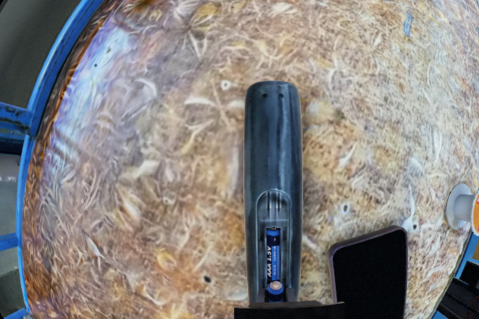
How far is the blue battery seen at 270,253 displaced sideways from the gripper fingers (millimetres)?

left by 3 mm

my fingertips and the dark remote control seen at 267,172, less than 200 mm apart? Return a boolean.

true

Is the solder wire reel positioned to the left or right of the gripper in this frame?

right

How far past the fingertips, in the pointing direction, is the blue battery seen at 270,253 (millimetres)?

about 18 mm

From the camera's perspective on the wrist, up or down to point at the blue battery seen at 270,253?

up

Is the solder wire reel higher or lower than the gripper's aim point in the wrist camera, and by what distance (millimetres)?

up by 45 mm

What's the approach-axis offset to the solder wire reel from the fingertips (millimetres)?

about 27 mm

